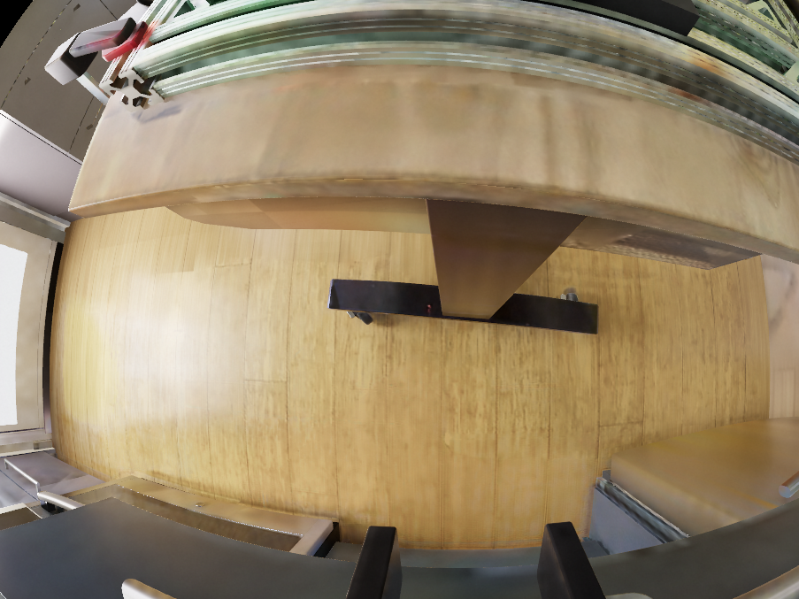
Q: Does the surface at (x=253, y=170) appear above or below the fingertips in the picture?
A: above
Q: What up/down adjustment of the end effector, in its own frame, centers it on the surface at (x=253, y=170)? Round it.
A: up 12 centimeters
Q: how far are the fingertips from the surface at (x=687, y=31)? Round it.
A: 23 centimeters
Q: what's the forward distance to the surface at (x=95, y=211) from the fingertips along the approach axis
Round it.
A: 9 centimeters
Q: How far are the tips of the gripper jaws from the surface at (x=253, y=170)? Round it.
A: 18 centimeters
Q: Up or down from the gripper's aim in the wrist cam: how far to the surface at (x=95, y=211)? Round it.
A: up 13 centimeters
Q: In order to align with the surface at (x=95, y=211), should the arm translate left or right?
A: left
